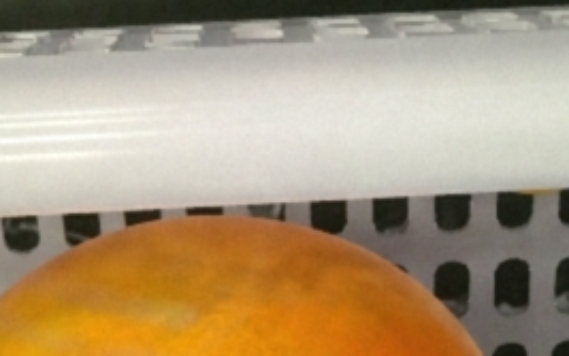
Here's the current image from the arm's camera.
Report the depth value at point (369, 41).
Options: 4.5 centimetres | 7.6 centimetres | 12.8 centimetres
Answer: 12.8 centimetres
Does point (246, 188) appear closer to the camera than point (467, 237) in this picture?
Options: Yes | No
Answer: Yes
Which is nearer to the camera, would you say: point (58, 82) or point (437, 26)?
Options: point (58, 82) | point (437, 26)
Answer: point (58, 82)
Depth estimate for point (550, 231), please.
Options: 123.7 centimetres | 72.6 centimetres | 42.6 centimetres | 25.0 centimetres
Answer: 25.0 centimetres
Are the camera and point (92, 1) separated by more than 40 centimetres?
Options: No | Yes
Answer: No
how far point (369, 41) from point (58, 82)
Options: 2.5 centimetres | 4.1 centimetres | 10.9 centimetres | 6.6 centimetres
Answer: 2.5 centimetres
